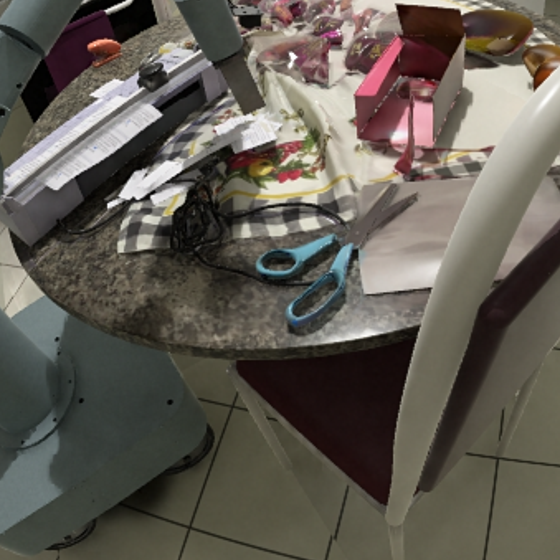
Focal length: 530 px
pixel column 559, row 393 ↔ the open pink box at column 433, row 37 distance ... 0.926 m
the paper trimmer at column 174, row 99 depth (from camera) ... 0.738 m
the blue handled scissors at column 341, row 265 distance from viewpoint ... 0.510 m
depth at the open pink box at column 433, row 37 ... 0.670 m
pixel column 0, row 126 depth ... 0.274 m
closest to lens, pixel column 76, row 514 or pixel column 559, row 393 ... pixel column 76, row 514
